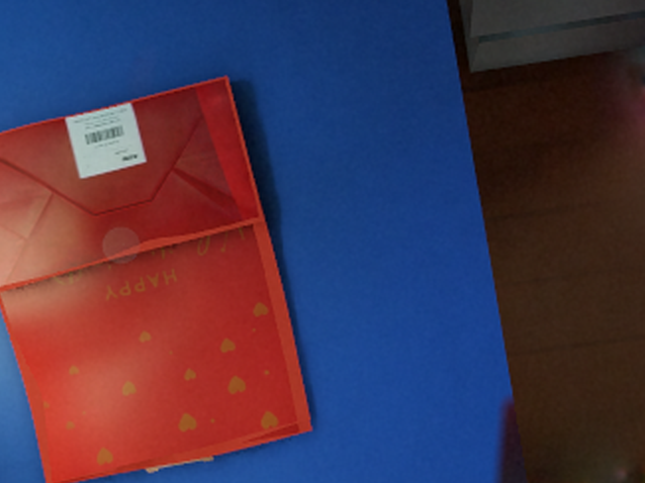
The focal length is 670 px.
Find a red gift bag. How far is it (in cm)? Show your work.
Position in the image: (76, 321)
Edge pixels: (90, 110), (183, 462)
Size in the image = √((183 - 90)² + (462 - 110)²) = 364 px
Actual size ≈ 23.5 cm
Distance = focal length × actual size / size in the image = 670 × 23.5 / 364 = 43.3 cm
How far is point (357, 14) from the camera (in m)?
0.44
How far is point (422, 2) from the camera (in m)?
0.44
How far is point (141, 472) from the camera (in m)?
0.44
